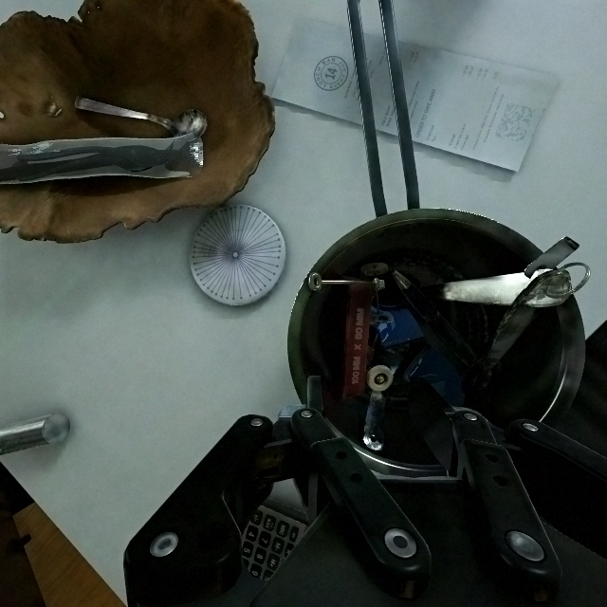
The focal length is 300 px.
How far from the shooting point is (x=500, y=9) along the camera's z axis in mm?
271

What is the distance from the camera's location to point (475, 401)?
0.242 meters

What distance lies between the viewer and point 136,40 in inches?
11.69

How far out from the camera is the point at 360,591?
57 millimetres

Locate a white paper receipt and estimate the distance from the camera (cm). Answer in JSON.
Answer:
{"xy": [510, 116], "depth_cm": 26.9}

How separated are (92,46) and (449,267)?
0.407 m

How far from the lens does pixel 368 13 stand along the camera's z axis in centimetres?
29.0

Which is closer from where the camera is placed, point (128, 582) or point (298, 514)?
point (128, 582)

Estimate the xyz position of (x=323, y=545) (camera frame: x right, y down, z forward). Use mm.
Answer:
(4, 54, 66)

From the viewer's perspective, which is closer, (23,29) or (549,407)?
(549,407)

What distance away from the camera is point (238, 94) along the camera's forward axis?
278mm

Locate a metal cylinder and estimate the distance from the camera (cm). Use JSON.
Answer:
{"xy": [21, 438], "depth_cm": 32.7}

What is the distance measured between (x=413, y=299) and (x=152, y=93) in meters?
0.335

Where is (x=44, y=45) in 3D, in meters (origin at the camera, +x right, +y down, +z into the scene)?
(-0.261, -0.260, 0.302)

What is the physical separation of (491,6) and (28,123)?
0.463m

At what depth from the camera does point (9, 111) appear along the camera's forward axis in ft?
0.999

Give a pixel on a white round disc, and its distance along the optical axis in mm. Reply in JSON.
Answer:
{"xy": [231, 260], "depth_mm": 308}

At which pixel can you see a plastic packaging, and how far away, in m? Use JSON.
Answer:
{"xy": [112, 152], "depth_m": 0.288}

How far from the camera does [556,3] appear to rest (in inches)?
10.36

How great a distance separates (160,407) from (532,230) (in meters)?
0.411
